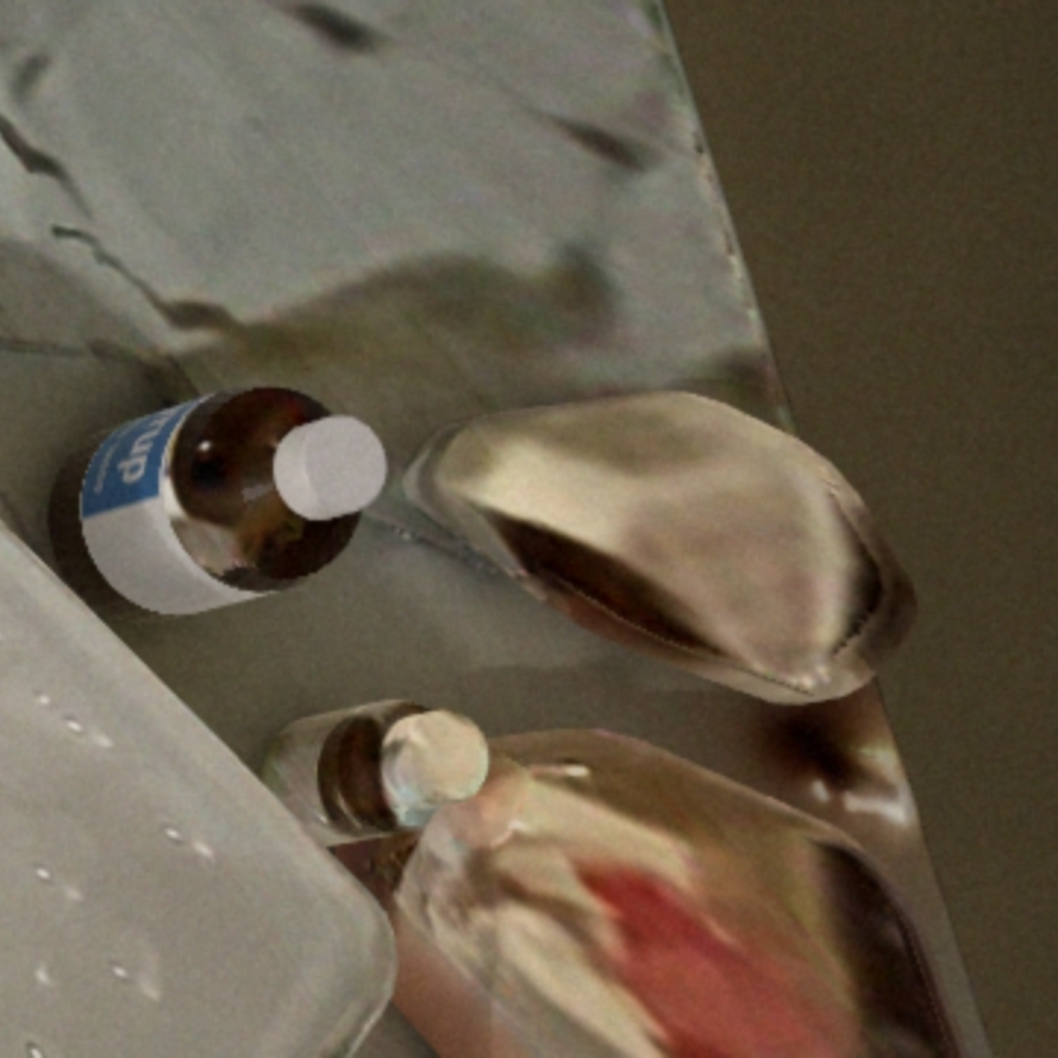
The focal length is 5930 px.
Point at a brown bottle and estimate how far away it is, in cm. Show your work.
Location: (130, 530)
Edge pixels: (172, 409), (227, 605)
Size in the image = √((227 − 172)² + (605 − 409)²) = 204 px
True size ≈ 6.4 cm
Distance from the camera = focal length × true size / size in the image = 5930 × 6.4 / 204 = 186.0 cm
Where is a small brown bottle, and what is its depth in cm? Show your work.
Location: (324, 774)
Edge pixels: (340, 711), (362, 840)
Size in the image = √((362 − 340)² + (840 − 711)²) = 131 px
True size ≈ 4.3 cm
Distance from the camera = focal length × true size / size in the image = 5930 × 4.3 / 131 = 194.6 cm
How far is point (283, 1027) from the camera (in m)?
1.803
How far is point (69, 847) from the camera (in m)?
1.776
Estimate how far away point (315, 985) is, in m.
1.809
